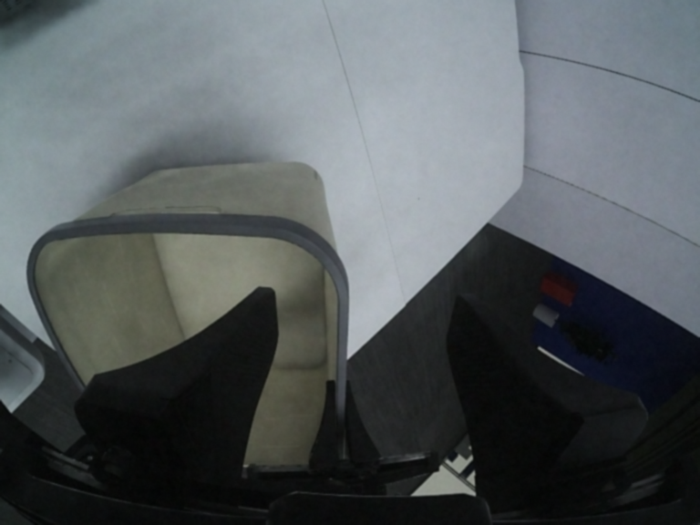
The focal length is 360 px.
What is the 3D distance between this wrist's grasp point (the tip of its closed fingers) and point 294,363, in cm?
44.8

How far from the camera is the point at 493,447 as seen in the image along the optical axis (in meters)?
0.079

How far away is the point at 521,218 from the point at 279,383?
116.6 centimetres

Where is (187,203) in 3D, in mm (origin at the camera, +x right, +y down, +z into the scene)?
(-115, -41, 234)

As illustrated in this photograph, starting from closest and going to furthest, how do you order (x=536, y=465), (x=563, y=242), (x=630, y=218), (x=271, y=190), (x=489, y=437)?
(x=536, y=465) → (x=489, y=437) → (x=271, y=190) → (x=630, y=218) → (x=563, y=242)

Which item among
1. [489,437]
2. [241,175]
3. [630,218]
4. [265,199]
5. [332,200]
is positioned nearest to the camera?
[489,437]

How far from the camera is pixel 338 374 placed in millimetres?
253

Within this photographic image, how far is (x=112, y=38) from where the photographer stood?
0.894 ft

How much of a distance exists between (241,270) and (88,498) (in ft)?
1.370

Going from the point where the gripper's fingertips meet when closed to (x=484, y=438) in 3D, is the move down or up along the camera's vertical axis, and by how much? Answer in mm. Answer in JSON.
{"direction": "down", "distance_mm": 31}

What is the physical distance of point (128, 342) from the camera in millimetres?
347

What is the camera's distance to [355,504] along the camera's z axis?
26 mm

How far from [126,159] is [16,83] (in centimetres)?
16.4

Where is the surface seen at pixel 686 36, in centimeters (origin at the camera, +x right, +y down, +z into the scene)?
(71.0, -47.6, 40.9)

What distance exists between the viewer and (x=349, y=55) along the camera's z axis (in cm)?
47.7

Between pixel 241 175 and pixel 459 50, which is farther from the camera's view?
pixel 459 50

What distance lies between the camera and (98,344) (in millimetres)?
293

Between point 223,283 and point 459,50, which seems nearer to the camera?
point 223,283

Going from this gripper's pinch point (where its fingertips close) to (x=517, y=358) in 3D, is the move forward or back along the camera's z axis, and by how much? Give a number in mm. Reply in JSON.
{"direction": "back", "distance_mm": 46}

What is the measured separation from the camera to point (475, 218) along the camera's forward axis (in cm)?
95.5

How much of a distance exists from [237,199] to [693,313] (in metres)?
1.402

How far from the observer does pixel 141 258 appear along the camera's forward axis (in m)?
0.382

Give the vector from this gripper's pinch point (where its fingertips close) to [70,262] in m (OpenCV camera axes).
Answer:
(-0.254, -0.017, 0.132)

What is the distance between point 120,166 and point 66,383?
125.9cm

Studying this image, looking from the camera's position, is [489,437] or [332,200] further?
[332,200]

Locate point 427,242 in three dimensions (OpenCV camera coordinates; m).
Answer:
(0.185, -0.047, 0.843)

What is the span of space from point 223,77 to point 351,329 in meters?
0.579
